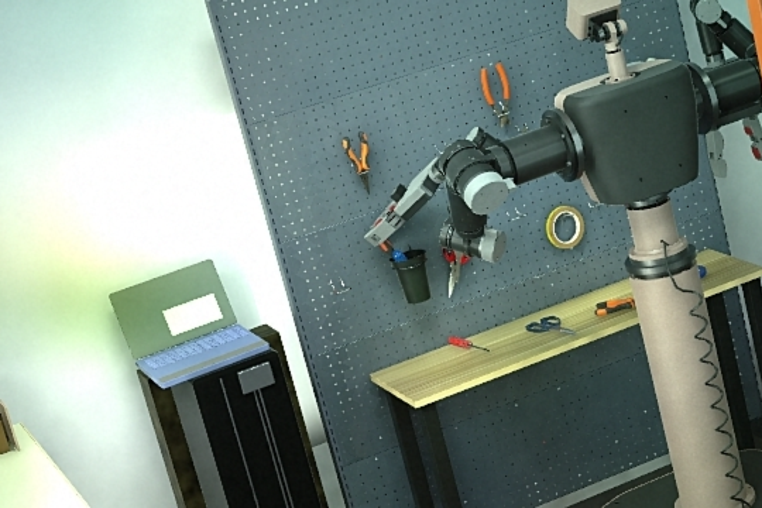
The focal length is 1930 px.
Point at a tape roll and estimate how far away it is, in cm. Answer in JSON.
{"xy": [577, 237], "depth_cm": 495.6}
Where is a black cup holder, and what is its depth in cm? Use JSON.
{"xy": [414, 281], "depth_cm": 471.9}
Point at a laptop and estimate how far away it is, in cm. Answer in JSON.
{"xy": [153, 316], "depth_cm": 467.6}
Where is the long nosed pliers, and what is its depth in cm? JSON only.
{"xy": [366, 184], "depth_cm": 470.9}
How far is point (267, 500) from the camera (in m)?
4.536
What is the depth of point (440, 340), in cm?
488.7
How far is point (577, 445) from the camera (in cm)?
508.8
